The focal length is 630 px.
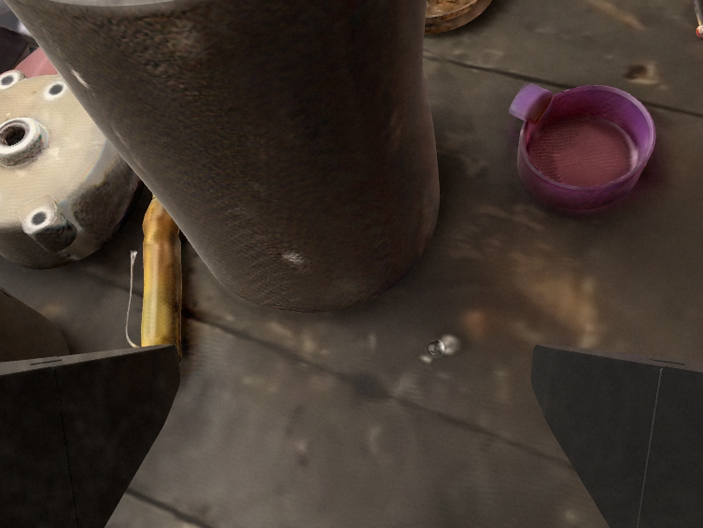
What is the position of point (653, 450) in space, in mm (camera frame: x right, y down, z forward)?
(49, 30, 102)

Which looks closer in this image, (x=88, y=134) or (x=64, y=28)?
(x=64, y=28)

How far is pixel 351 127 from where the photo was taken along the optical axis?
169mm

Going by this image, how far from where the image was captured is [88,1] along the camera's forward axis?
123 millimetres

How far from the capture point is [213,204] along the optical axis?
0.19 metres

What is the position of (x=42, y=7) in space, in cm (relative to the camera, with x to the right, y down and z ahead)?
(-6.3, -5.2, 12.8)

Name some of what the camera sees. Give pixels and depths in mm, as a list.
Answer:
- purple plastic cap (594, 151): 272 mm
- small carbon brush (695, 1): 299 mm

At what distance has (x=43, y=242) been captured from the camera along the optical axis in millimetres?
258

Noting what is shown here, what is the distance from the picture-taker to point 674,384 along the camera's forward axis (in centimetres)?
9.6

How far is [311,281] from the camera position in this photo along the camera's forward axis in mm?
233

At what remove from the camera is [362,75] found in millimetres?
157

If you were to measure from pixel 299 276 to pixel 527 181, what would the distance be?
10.7 cm

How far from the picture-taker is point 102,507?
11.6 centimetres

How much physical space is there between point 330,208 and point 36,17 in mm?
94

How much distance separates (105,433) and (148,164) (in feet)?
0.28

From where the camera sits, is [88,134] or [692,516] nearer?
[692,516]

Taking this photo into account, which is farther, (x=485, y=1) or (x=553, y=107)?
(x=485, y=1)
